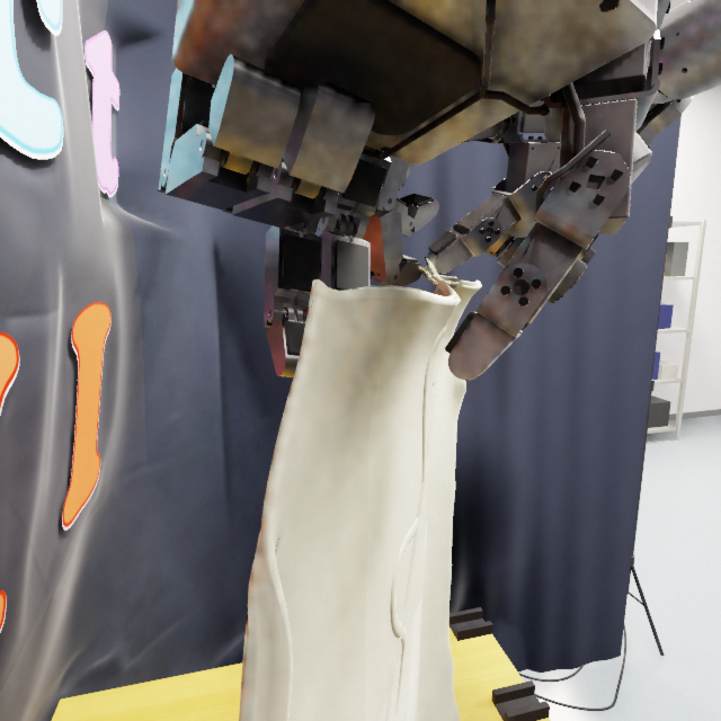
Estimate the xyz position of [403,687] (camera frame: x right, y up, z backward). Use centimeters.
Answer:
(3.0, -22.6, -32.6)

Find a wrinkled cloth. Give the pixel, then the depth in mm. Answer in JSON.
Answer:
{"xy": [355, 531], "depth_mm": 198}

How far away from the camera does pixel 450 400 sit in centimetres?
48.1

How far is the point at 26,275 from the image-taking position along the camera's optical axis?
41.4cm

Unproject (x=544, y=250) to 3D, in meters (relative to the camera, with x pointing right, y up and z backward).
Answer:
(0.073, 0.044, -0.188)

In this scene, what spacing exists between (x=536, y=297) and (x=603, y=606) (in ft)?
6.500

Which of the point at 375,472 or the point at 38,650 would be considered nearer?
the point at 375,472

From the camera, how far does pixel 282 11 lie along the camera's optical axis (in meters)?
0.150

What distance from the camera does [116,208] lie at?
87.8 centimetres

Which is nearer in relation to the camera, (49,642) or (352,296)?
(352,296)

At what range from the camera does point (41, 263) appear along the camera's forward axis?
1.450ft

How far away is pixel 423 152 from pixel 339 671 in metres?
0.240

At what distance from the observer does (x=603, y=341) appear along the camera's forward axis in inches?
59.32

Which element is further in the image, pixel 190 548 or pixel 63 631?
pixel 190 548

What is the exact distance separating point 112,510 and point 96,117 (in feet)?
2.329

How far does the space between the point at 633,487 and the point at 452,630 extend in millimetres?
1061

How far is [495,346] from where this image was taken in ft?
0.651

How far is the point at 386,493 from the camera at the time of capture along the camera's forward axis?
0.760 feet
